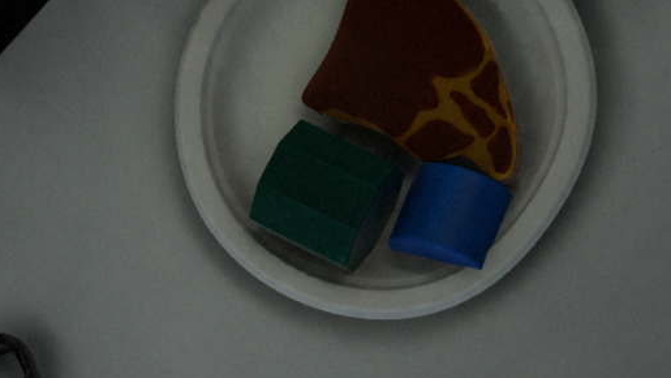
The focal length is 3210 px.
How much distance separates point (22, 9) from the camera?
1.976 m

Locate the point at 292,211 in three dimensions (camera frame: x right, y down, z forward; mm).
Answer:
(-15, 8, 1114)

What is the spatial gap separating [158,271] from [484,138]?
0.425 feet

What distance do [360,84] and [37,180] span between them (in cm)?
12.7

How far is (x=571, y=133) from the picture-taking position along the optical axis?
3.684 ft

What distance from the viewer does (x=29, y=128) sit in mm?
1177

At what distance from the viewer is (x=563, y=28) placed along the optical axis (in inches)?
44.45

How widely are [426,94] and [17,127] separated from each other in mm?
155

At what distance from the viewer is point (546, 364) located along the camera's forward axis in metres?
1.130

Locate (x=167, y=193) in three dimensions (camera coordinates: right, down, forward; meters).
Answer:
(-0.061, 0.002, 1.164)

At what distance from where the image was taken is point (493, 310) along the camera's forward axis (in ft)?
3.729

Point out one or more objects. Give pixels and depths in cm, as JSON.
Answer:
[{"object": "green faceted block", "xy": [299, 197], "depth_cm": 111.1}, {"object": "blue half round block", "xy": [456, 205], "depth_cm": 111.8}, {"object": "toy steak", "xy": [373, 69], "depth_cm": 114.2}]

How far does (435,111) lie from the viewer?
1134 mm

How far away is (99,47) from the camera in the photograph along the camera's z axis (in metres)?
1.177

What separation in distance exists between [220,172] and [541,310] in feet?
0.408
